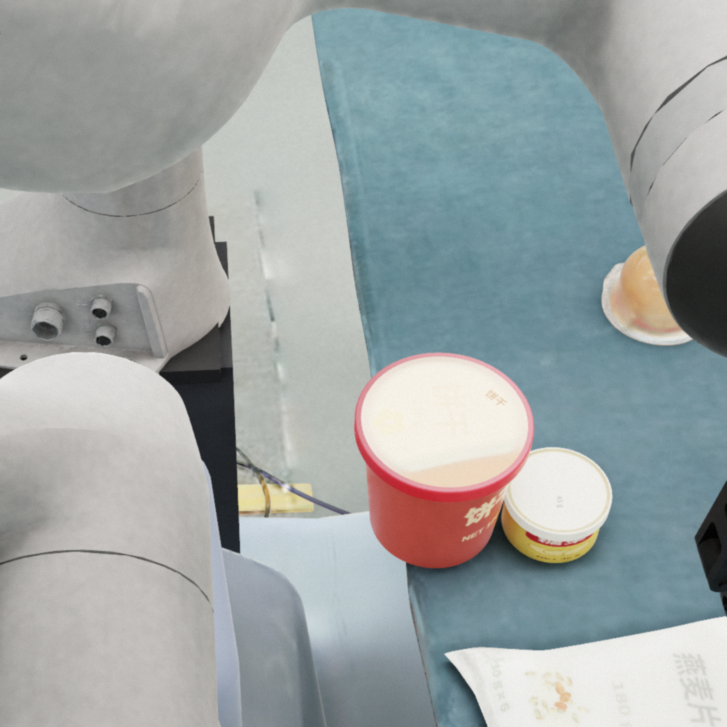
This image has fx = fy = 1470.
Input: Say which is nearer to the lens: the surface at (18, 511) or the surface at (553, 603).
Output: The surface at (18, 511)
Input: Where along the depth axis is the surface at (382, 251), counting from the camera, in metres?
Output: 1.234 m
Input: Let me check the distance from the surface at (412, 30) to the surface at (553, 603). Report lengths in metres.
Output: 0.653 m
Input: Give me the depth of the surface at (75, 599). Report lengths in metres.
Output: 0.546 m
